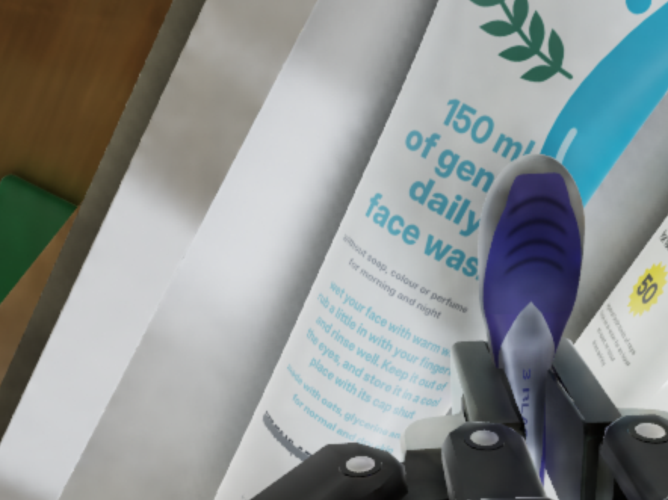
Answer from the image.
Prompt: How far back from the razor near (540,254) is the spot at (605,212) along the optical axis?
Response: ~2.6 inches

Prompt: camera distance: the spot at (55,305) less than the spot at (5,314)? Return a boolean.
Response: true

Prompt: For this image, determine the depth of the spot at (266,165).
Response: ~8.0 inches

